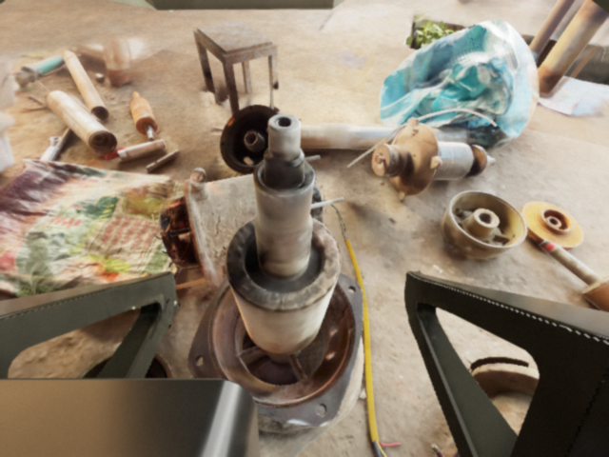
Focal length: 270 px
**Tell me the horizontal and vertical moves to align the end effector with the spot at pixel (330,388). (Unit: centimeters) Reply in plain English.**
I'd say 3.9 cm to the right and 24.8 cm down.

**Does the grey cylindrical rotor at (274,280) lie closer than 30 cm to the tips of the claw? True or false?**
true

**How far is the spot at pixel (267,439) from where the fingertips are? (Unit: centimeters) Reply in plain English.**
39.1 cm from the fingertips.

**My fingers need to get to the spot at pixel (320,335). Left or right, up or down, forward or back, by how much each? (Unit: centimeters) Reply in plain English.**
Travel 3.5 cm to the right, 29.5 cm down and 31.6 cm forward.

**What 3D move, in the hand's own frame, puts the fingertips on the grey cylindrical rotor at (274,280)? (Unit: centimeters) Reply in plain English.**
The TCP reaches the grey cylindrical rotor at (274,280) after a tool-frame translation of 2.0 cm to the left, 6.1 cm down and 11.1 cm forward.

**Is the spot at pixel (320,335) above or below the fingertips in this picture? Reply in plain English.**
In the picture, the spot at pixel (320,335) is below the fingertips.

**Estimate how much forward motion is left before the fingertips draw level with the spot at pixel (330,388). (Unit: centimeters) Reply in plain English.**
About 16.3 cm.

